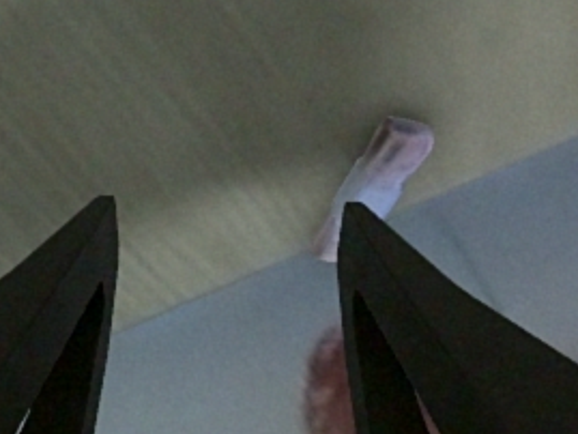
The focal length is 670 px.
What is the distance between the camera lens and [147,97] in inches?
7.31

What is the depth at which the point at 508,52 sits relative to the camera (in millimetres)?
196

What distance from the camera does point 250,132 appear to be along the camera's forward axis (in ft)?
0.664

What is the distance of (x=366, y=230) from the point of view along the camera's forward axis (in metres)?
0.101

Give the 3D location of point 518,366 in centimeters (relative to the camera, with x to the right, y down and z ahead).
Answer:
(2.1, 1.3, 6.9)

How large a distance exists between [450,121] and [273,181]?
58mm

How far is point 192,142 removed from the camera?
202 mm

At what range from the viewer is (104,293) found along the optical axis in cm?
10.6

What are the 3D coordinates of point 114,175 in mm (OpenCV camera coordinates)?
(-55, -14, 206)

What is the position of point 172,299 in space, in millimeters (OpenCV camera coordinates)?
(-45, 30, 261)

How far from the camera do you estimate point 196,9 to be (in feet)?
0.547

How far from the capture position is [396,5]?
177 mm

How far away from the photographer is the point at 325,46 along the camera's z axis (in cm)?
18.3
